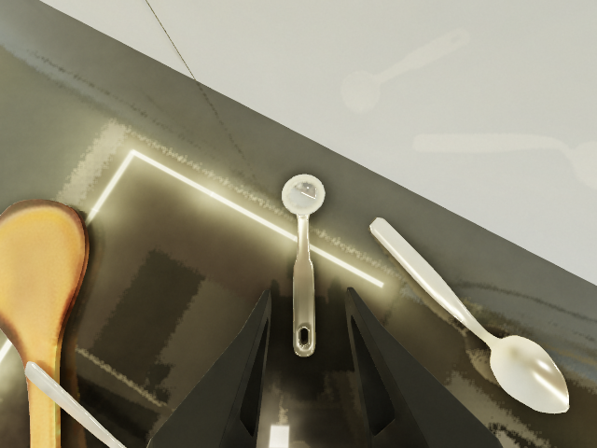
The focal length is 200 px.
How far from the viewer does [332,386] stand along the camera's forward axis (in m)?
0.133

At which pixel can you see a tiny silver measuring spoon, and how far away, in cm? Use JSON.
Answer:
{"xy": [303, 203], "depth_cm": 14.4}

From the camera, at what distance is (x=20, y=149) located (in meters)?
0.151

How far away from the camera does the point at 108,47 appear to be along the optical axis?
160 mm

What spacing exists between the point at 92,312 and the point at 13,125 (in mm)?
155

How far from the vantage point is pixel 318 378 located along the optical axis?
0.134 metres

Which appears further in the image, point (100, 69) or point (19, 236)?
point (100, 69)

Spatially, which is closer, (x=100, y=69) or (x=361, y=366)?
(x=361, y=366)

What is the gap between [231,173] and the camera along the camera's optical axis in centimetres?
14.9

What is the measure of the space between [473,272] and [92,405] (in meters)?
0.270

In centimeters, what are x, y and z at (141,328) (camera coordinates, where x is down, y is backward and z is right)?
(7.0, -13.7, -10.6)

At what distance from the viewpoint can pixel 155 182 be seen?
5.84 inches

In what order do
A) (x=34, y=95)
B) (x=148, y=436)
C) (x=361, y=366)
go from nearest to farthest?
(x=361, y=366), (x=148, y=436), (x=34, y=95)

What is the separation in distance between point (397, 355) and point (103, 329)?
181 mm

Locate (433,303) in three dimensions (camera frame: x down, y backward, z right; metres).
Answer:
(0.055, -0.139, 0.092)

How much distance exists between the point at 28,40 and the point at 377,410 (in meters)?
0.347

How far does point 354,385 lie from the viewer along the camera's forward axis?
0.133 meters

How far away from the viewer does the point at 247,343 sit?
0.083 metres

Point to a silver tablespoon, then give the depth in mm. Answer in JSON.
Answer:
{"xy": [517, 371], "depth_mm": 131}
